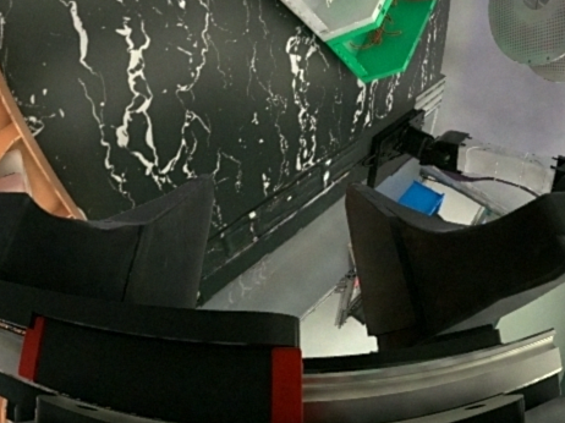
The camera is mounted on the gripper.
is point (87, 29) more right than the gripper fingers
1. No 2. Yes
Answer: 1
fingertips to point (303, 25) under 600 millimetres?
1. No 2. Yes
Answer: 2
side-to-side offset of point (339, 148) from fingertips
1. left: 108 millimetres 2. right: 108 millimetres
Answer: 2
